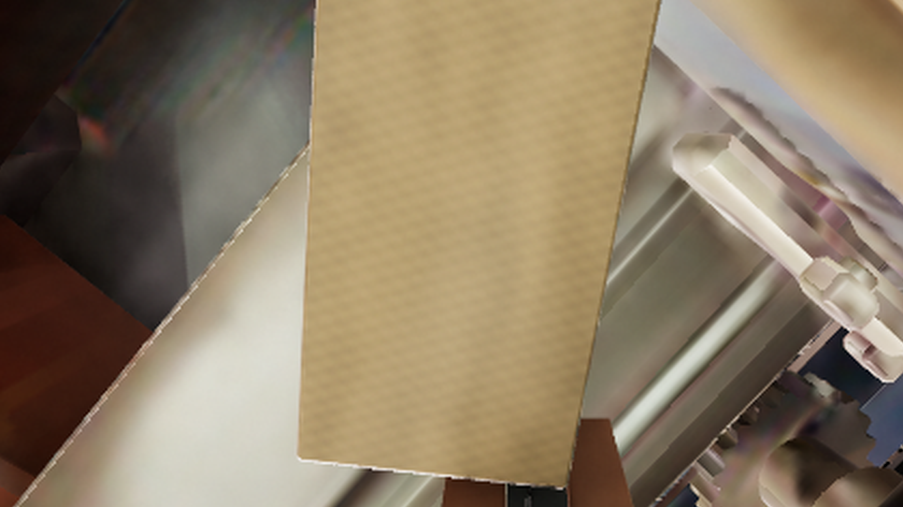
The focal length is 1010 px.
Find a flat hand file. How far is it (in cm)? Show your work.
Pixel: (482, 61)
Endpoints: (309, 140), (631, 154)
Size in pixels = √((631 − 309)² + (154 − 140)²) = 322 px
True size ≈ 2.2 cm
Distance from the camera = focal length × true size ÷ size in pixels = 1010 × 2.2 ÷ 322 = 6.9 cm
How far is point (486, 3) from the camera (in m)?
0.067
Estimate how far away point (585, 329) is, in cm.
7.4
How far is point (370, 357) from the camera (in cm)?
7.5
